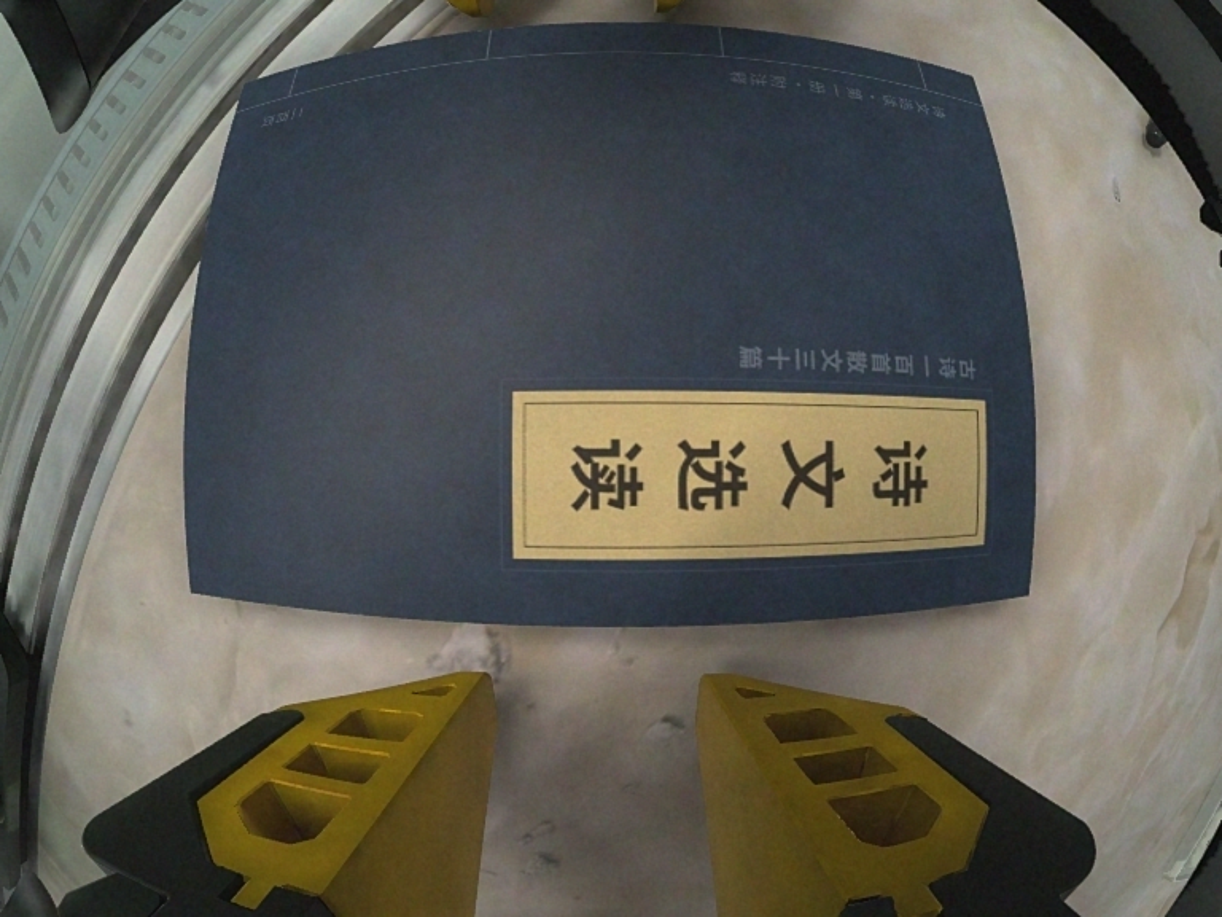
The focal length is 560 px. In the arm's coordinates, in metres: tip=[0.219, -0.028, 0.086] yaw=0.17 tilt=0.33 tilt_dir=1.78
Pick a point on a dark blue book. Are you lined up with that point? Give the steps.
Dark blue book: pixel (794, 370)
Going straight down, the gripper lands at: (598, 672)
Offset right in the image ≈ 0.035 m
Offset up in the image ≈ 0.059 m
Image right, in the arm's axes = (cos(yaw), sin(yaw)) = (cos(0.17), sin(0.17)) = (0.986, 0.169)
Image up, in the arm's axes = (-sin(yaw), cos(yaw)) = (-0.169, 0.986)
Move = offset right · image right + offset up · image up = 0.035 · (0.986, 0.169) + 0.059 · (-0.169, 0.986) = (0.025, 0.064) m
Goal = tip + move = (0.219, -0.028) + (0.025, 0.064) = (0.244, 0.036) m
Distance to move = √(0.025² + 0.064²) = 0.069 m
Lined up (within 0.02 m)? 0.069 ≥ 0.02, so no
